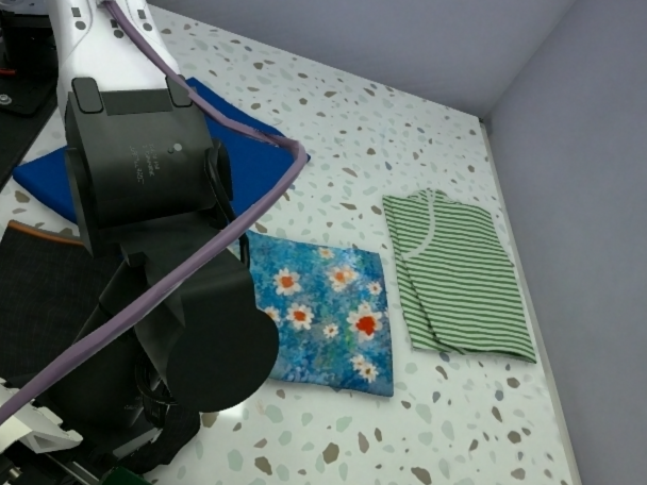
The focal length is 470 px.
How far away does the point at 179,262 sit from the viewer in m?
0.225

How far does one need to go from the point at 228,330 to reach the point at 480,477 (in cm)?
42.9

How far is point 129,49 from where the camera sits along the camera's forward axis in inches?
10.00

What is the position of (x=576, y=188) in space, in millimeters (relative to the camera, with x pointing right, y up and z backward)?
(377, 80, -700)

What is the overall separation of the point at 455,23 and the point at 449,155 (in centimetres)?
24.2

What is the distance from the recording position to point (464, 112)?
3.322 ft

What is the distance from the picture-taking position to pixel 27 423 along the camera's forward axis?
0.686ft

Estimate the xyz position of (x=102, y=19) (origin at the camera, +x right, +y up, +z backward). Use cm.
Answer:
(-11.8, 11.9, -25.0)

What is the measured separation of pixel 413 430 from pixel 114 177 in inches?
16.88

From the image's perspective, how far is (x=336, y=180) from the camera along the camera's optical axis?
2.375 ft

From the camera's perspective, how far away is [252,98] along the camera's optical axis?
2.538 feet

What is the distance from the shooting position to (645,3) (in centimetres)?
66.0

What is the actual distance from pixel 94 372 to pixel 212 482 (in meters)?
0.222

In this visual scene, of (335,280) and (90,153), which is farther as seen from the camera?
(335,280)

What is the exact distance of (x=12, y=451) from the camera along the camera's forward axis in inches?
9.42

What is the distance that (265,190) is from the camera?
65.3 cm

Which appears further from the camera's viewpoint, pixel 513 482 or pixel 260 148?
pixel 260 148

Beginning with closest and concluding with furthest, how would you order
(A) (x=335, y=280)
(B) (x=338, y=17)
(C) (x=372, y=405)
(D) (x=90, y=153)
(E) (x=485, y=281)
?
(D) (x=90, y=153)
(C) (x=372, y=405)
(A) (x=335, y=280)
(E) (x=485, y=281)
(B) (x=338, y=17)

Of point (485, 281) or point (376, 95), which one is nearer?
point (485, 281)

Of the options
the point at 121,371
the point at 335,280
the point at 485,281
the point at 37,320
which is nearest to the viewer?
the point at 121,371

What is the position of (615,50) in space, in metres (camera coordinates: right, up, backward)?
(0.431, 0.284, -0.692)

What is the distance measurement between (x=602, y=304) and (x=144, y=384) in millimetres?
583

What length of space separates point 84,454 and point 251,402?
0.248 m
